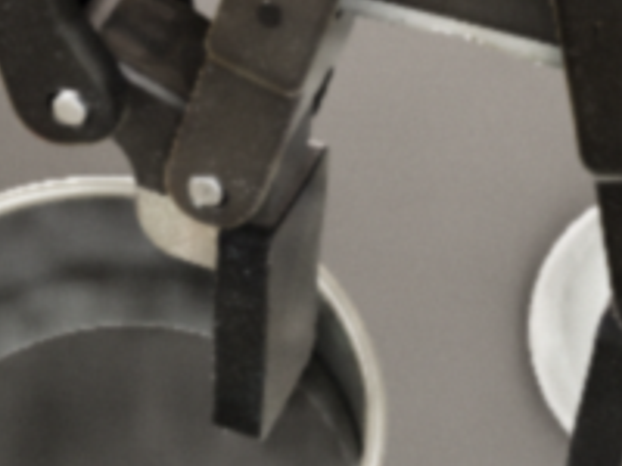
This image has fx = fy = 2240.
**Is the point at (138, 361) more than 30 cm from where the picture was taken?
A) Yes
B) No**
A

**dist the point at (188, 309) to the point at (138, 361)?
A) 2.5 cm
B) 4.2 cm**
A

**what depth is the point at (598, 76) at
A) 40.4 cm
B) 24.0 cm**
B

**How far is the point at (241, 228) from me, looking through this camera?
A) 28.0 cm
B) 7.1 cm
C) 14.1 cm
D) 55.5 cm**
A

